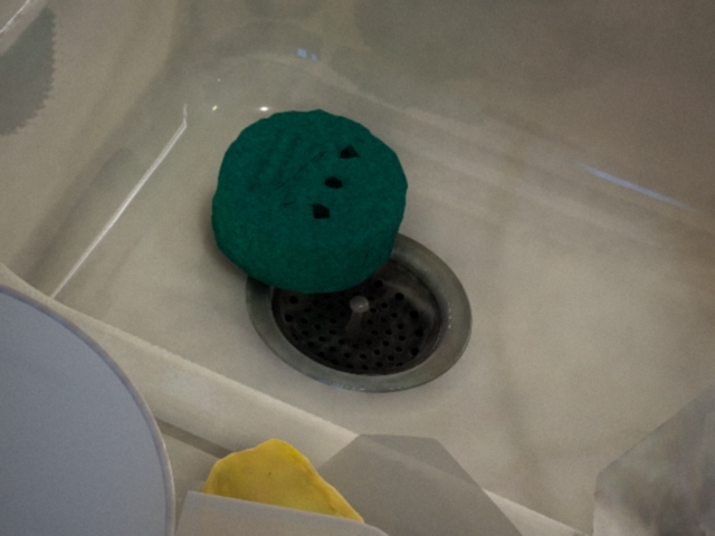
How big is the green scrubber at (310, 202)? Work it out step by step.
True size ~ 9.4 cm
Opposite edges: (219, 173), (398, 230)
Size in pixels = sqrt((398 - 219)**2 + (230 - 173)**2) = 188 px
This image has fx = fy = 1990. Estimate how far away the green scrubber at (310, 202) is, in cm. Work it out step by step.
Depth = focal length * true size / size in pixels = 1990 * 9.4 / 188 = 99.5 cm
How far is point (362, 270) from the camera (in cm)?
100.4
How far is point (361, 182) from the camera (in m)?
1.007
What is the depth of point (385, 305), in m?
1.036
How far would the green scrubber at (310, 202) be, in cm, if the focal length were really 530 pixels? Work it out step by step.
Depth = focal length * true size / size in pixels = 530 * 9.4 / 188 = 26.5 cm
